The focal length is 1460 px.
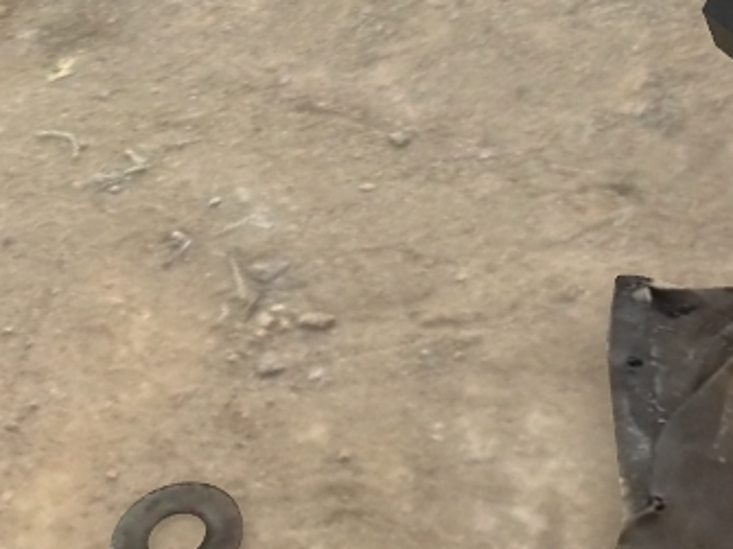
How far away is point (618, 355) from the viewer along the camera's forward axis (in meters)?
0.627

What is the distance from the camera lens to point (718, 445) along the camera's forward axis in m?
0.589

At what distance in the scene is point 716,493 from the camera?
57.2 centimetres

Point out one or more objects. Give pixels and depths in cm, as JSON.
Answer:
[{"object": "dark brown crumpled strip", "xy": [696, 539], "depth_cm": 55.6}, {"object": "small grey disc", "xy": [219, 545], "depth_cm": 60.0}]

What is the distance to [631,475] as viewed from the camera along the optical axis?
1.917ft

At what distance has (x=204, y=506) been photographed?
2.025 feet
